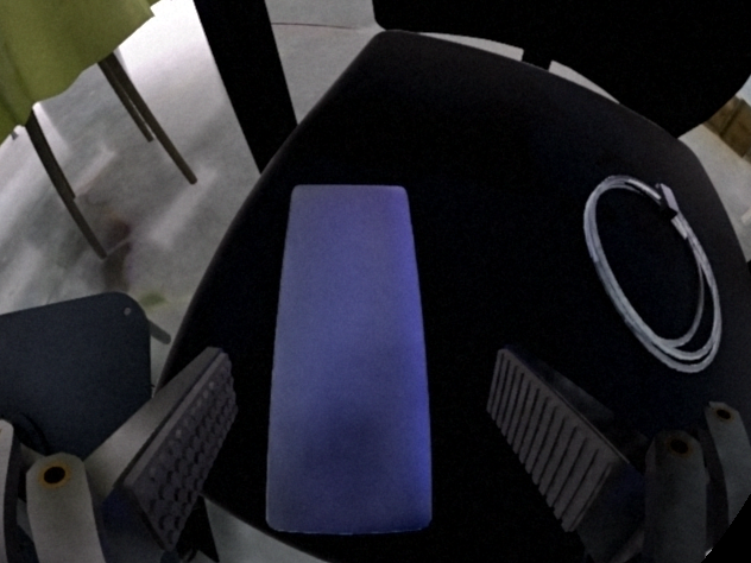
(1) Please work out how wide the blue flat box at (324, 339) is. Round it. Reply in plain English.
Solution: From the image, the width of the blue flat box at (324, 339) is estimated at 2 inches.
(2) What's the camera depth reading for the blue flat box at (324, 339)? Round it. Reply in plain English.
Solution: The range from the camera to the blue flat box at (324, 339) is 5 inches.
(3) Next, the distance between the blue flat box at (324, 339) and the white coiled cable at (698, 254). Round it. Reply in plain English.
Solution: The Euclidean distance from the blue flat box at (324, 339) to the white coiled cable at (698, 254) measures 12 inches.
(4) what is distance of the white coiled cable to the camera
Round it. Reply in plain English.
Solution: The distance between the camera and the white coiled cable comes out to 6 inches.
